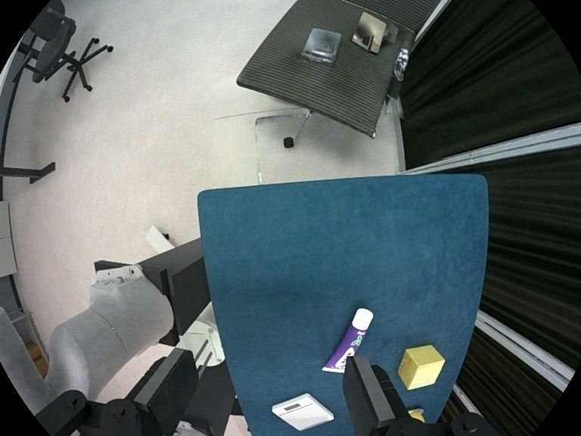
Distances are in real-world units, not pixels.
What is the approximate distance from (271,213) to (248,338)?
0.249 m

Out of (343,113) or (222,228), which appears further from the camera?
(343,113)

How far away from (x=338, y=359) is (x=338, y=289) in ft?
0.498

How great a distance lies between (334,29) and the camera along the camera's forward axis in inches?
23.15

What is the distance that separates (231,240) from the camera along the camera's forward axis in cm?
37.4

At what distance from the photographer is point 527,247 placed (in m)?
0.331

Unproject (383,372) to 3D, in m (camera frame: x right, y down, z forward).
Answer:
(0.036, 0.059, 0.067)

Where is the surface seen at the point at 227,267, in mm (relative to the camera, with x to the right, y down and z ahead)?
(-112, 88, 378)

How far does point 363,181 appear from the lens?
1.188 ft

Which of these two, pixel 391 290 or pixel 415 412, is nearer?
pixel 391 290

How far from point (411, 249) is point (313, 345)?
0.865 ft

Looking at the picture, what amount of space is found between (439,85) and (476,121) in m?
0.231

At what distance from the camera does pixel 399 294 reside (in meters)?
0.377

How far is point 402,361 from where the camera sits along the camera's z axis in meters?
0.387

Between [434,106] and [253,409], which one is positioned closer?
[253,409]

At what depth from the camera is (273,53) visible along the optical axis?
601 millimetres

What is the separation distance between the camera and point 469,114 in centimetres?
46.7
